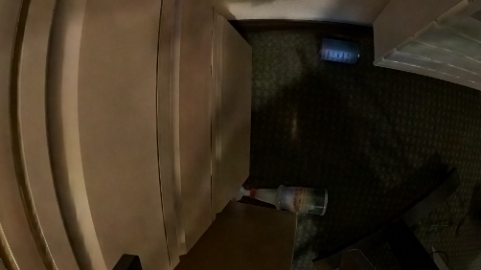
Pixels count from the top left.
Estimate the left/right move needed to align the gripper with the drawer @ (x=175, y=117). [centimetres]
left 7.2 centimetres
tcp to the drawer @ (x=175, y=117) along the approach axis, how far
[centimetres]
17.6 centimetres
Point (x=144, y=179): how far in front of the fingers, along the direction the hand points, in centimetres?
11.0 centimetres
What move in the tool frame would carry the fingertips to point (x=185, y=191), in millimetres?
left 67 millimetres, then down 42 millimetres, then forward 189 millimetres
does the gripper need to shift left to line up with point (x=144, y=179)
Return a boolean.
true
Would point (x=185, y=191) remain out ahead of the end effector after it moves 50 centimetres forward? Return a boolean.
false
